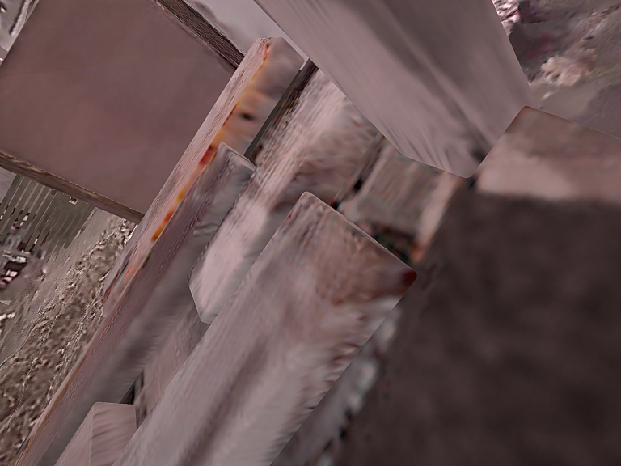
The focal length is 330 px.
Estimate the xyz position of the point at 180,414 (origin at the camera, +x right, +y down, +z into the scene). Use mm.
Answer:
(-52, 73, 134)

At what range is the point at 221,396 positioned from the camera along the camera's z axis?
121 millimetres

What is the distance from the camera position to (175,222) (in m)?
0.233

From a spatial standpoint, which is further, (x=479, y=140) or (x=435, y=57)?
(x=479, y=140)

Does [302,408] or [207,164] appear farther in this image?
[207,164]

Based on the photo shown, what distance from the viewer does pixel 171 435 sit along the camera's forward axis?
133mm

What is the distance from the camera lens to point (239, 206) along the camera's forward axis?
173 millimetres

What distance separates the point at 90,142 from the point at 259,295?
22.70 inches

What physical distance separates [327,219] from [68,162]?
598mm

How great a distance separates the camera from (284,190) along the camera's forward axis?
0.148 metres

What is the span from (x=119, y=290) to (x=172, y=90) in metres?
0.461

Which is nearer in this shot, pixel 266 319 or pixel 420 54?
pixel 420 54

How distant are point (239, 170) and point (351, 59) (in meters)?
0.120

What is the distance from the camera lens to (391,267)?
0.104m

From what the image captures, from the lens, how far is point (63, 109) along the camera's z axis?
529mm

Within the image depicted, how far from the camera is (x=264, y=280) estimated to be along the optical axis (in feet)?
0.430

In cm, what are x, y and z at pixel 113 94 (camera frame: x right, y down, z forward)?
(-32.8, -23.1, 55.7)
